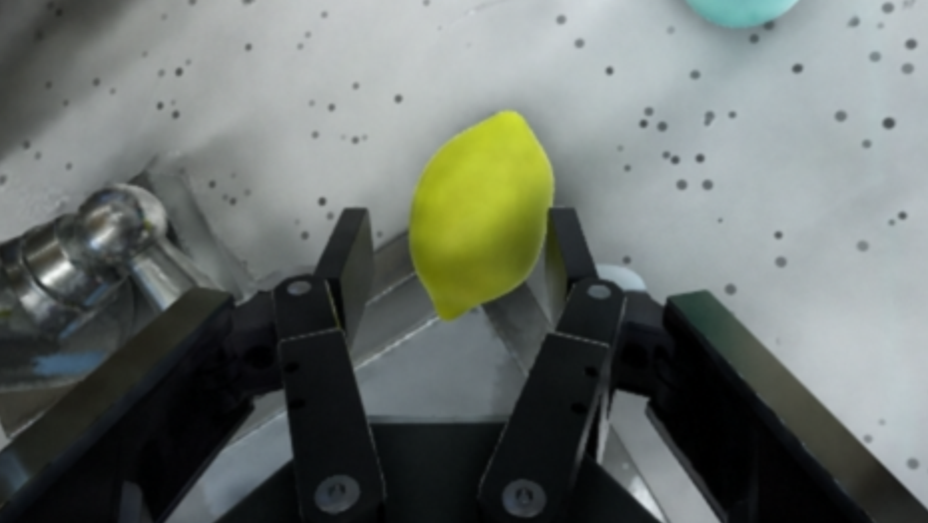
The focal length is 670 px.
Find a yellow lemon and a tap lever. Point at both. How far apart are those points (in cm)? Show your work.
Yellow lemon: at (464, 210), depth ≈ 17.4 cm
Tap lever: at (112, 214), depth ≈ 17.9 cm
Gap in the image plane ≈ 9.5 cm
Depth gap = 17.9 - 17.4 = 0.5 cm
Total distance = √(gap in the image plane² + depth gap²) = √(9.5² + 0.5²) = 9.5 cm
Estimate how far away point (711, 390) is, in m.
0.121
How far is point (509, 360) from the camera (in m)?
0.271
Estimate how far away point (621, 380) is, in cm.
14.1
